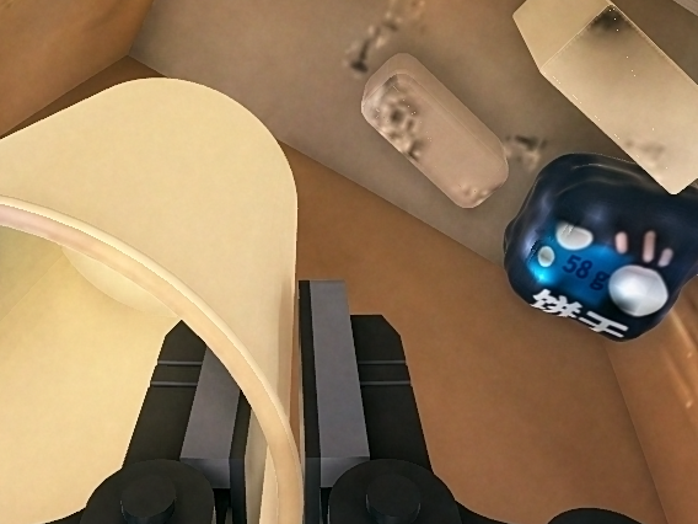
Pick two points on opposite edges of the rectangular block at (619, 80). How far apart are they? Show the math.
True span ≈ 2.6 cm
Endpoints: (586, 115), (654, 44)
Span in pixels = sqrt((654 - 586)^2 + (115 - 44)^2) = 98 px
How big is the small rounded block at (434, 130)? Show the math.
True span ≈ 6.0 cm
Endpoints: (374, 73), (496, 190)
Span in pixels = sqrt((496 - 374)^2 + (190 - 73)^2) = 169 px
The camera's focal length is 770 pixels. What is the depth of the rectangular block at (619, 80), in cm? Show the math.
Distance from the camera = focal length * true span / span in pixels = 770 * 2.6 / 98 = 20.4 cm
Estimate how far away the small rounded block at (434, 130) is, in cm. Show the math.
Distance from the camera = focal length * true span / span in pixels = 770 * 6.0 / 169 = 27.3 cm
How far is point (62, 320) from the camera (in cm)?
15.4
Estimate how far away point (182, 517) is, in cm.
7.1
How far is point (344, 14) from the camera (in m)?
0.290
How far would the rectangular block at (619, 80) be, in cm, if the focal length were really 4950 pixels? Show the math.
Distance from the camera = focal length * true span / span in pixels = 4950 * 2.6 / 98 = 131.3 cm
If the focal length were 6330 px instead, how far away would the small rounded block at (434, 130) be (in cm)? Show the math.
Distance from the camera = focal length * true span / span in pixels = 6330 * 6.0 / 169 = 224.7 cm
